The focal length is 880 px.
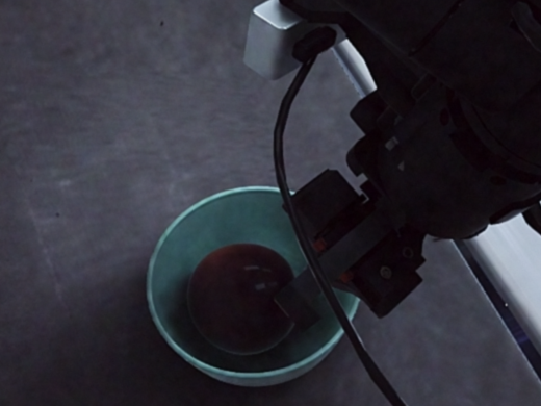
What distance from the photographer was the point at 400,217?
1.119 feet

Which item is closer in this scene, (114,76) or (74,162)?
(74,162)

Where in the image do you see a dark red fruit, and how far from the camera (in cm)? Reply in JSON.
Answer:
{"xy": [245, 281], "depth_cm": 47.6}

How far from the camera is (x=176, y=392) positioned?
51.7cm

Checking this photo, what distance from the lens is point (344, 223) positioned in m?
0.350

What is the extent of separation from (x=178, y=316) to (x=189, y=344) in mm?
18

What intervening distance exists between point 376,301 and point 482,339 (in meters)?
0.198

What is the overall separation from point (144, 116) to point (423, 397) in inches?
11.03

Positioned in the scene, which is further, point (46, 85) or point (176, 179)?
point (46, 85)

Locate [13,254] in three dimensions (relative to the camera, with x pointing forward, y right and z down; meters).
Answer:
(0.574, -0.167, 0.033)

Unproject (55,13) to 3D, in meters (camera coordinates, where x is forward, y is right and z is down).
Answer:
(0.692, -0.168, -0.148)

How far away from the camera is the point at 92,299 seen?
1.815ft

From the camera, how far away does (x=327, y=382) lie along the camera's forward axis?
0.515 metres

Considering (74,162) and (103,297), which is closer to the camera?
(103,297)

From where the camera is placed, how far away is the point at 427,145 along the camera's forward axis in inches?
12.26

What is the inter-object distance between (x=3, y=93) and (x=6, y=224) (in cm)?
11.5

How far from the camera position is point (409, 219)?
0.340m

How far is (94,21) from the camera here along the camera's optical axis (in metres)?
0.685
